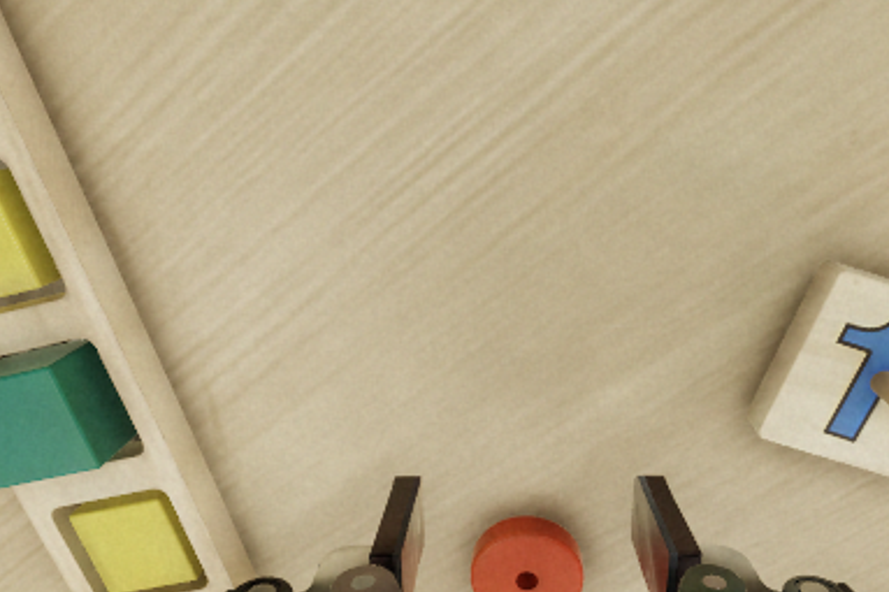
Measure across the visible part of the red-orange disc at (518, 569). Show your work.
Actual size ≈ 3.6 cm
Edges: (471, 569), (582, 569)
Size in the image = 582 - 471 = 111 px
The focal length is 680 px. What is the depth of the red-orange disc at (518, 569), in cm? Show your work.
Depth = focal length * actual size / size in the image = 680 * 3.6 / 111 = 22.1 cm
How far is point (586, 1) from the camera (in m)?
0.170
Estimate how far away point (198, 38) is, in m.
0.176
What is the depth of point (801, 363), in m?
0.188
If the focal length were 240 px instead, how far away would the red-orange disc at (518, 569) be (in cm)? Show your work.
Depth = focal length * actual size / size in the image = 240 * 3.6 / 111 = 7.8 cm
